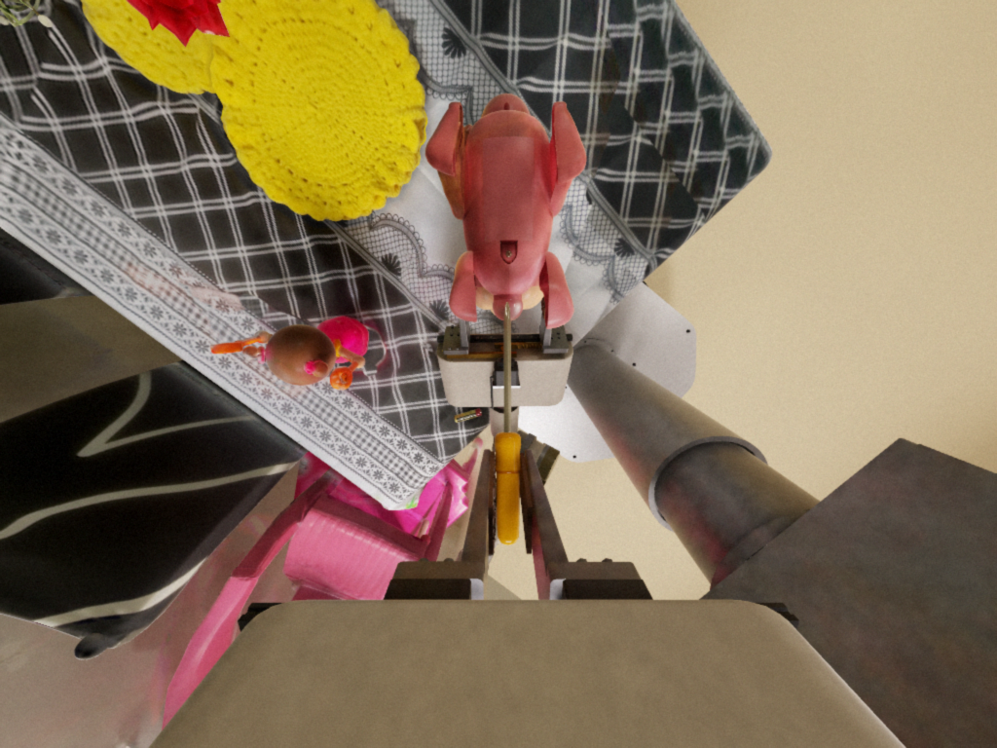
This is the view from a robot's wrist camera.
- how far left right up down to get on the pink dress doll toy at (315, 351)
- I'd say 23.0 cm to the left and 3.4 cm up.
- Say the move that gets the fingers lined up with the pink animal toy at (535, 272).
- 2.0 cm to the right and 11.4 cm up to line up with the pink animal toy at (535, 272).
